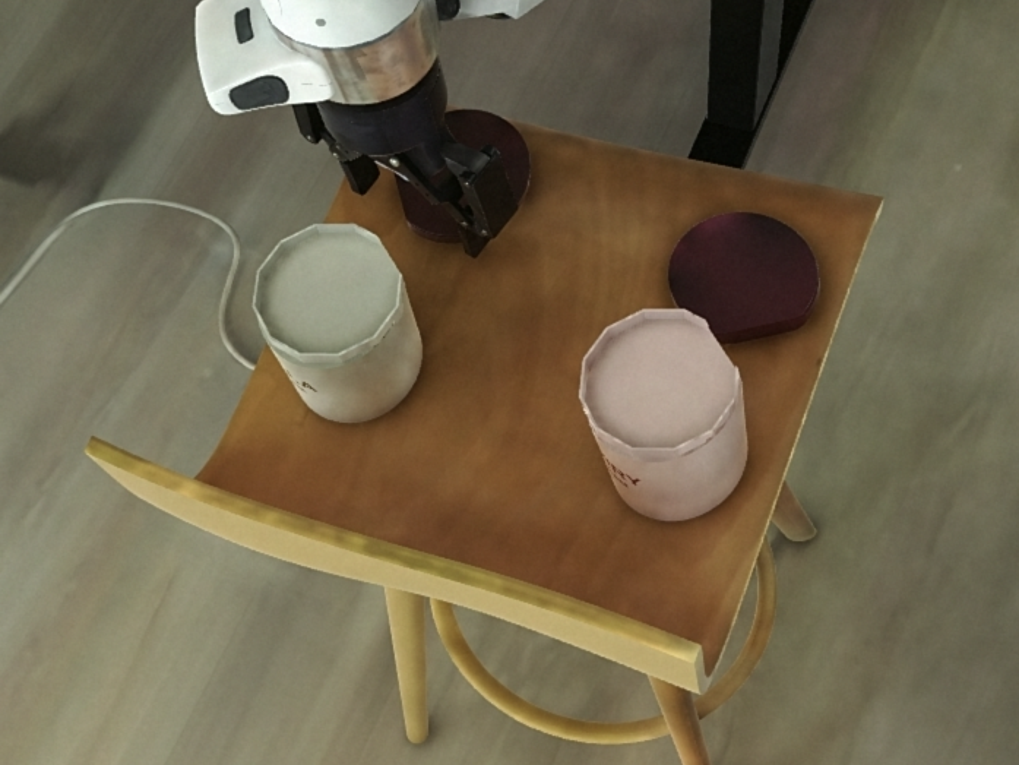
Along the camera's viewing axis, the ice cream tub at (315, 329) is 32 inches out.
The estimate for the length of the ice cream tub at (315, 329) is 5 inches.
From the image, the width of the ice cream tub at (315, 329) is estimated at 3 inches.
